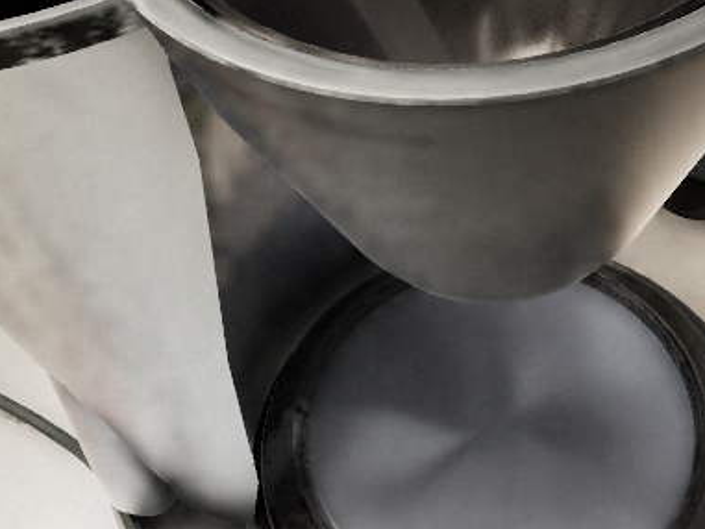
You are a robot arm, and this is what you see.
How far away does the spot at pixel (78,174) sit from the point where this was shot? Report lengths in millimeters. Just the number.
248

Find the depth of the spot at pixel (644,137). Report lengths in millimeters. Just the number.
213

I need to know which is nearer the camera, the spot at pixel (567,119) or the spot at pixel (446,221).
spot at pixel (567,119)

Report the depth value at the spot at pixel (630,269). Report lengths in millimeters. Just the number.
489

Can you tell me which is farther away, the spot at pixel (308,309) or the spot at pixel (110,47)?
spot at pixel (308,309)

What distance is there between the spot at pixel (78,174) and the spot at pixel (110,47)? Report lengths in millimeters. Just the number.
35

